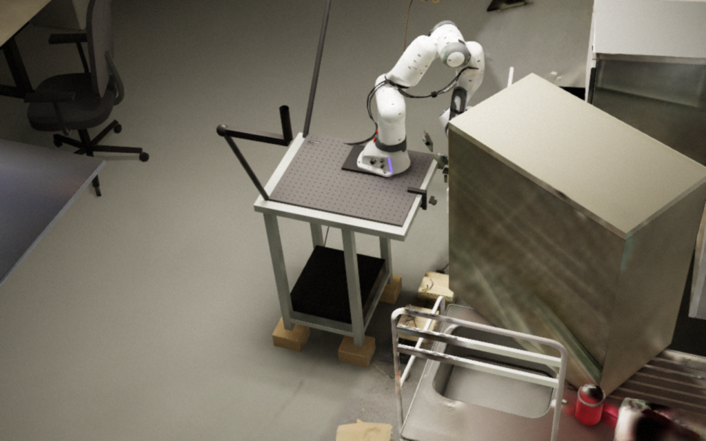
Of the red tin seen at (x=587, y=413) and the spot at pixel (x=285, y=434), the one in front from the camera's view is the red tin seen at (x=587, y=413).
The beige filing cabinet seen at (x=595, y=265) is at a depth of 277 centimeters.
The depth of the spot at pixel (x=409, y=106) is 587 centimeters.
